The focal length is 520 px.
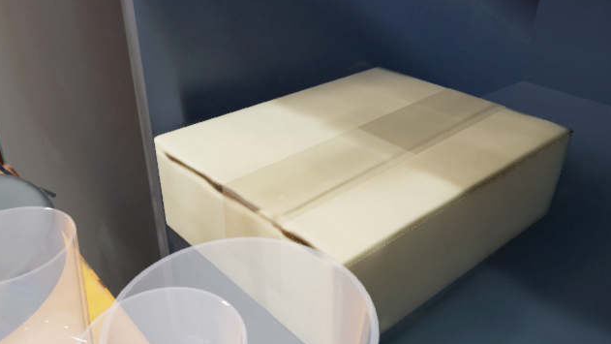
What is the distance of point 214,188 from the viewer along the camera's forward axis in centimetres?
26.8

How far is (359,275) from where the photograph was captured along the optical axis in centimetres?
22.0

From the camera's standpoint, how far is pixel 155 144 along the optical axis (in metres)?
0.307

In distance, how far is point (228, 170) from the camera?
0.899 ft

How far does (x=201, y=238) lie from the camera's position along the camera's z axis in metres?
0.301

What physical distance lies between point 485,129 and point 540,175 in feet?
0.139

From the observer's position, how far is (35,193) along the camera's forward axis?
300mm

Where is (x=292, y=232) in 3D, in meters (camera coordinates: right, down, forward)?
(-0.006, 0.026, 0.228)

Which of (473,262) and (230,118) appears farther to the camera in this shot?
(230,118)

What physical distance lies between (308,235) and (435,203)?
2.63 inches

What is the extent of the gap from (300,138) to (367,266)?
0.110 m

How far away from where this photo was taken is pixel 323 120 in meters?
0.330

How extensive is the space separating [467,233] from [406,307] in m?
0.052

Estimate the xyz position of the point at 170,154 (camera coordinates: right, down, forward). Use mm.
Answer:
(-77, -10, 295)

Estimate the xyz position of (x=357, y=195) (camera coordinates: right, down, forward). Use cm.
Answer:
(2.5, 1.1, 25.5)

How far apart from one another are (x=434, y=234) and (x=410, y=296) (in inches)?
1.35

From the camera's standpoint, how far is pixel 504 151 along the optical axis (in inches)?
11.74

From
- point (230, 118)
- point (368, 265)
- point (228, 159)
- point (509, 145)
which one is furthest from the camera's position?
point (230, 118)

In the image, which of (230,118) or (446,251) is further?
(230,118)

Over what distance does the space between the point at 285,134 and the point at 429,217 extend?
10.8 cm

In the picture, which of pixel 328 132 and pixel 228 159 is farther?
pixel 328 132

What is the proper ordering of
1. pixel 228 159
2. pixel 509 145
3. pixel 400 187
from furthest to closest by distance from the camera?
pixel 509 145 → pixel 228 159 → pixel 400 187

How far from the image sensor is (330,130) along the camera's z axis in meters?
0.318
